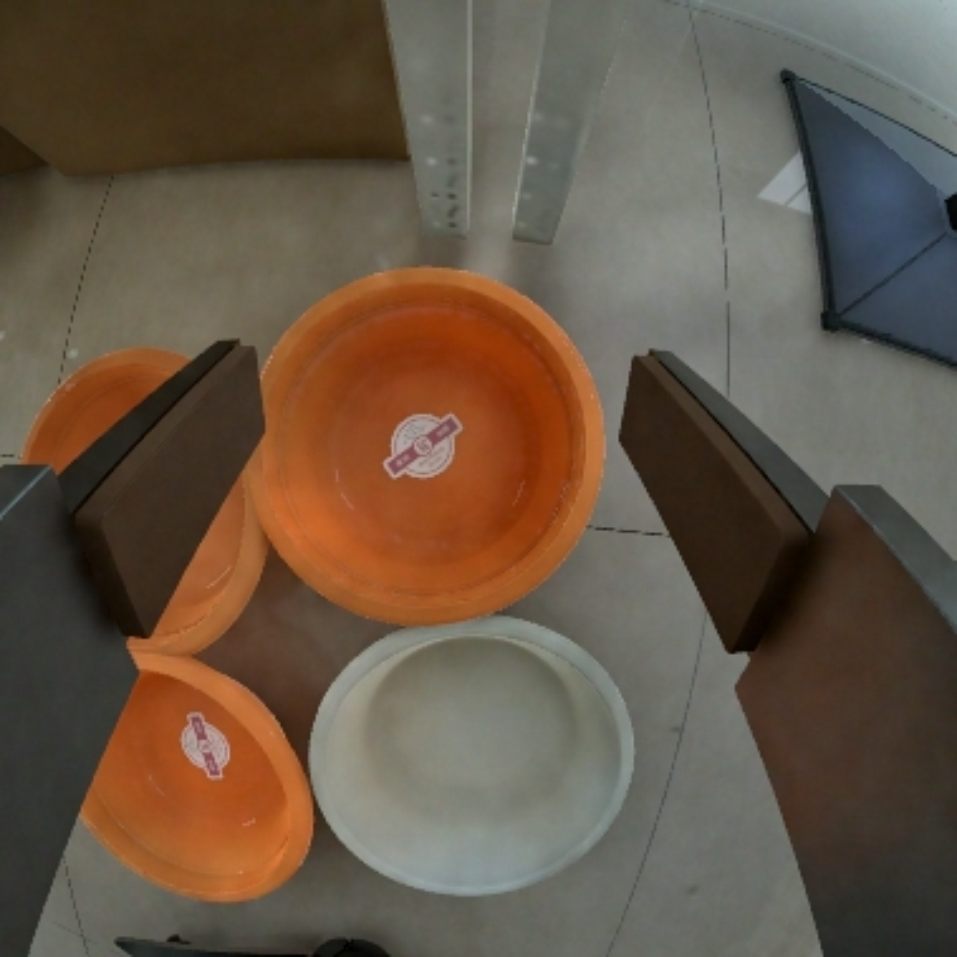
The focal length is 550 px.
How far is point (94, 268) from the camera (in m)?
0.593
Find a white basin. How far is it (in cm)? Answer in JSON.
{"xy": [443, 809], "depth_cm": 53.3}
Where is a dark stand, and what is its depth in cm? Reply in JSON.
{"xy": [953, 243], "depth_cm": 45.1}
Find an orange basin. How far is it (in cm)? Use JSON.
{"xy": [448, 488], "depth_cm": 55.0}
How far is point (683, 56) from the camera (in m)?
0.548
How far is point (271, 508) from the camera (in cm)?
44.0
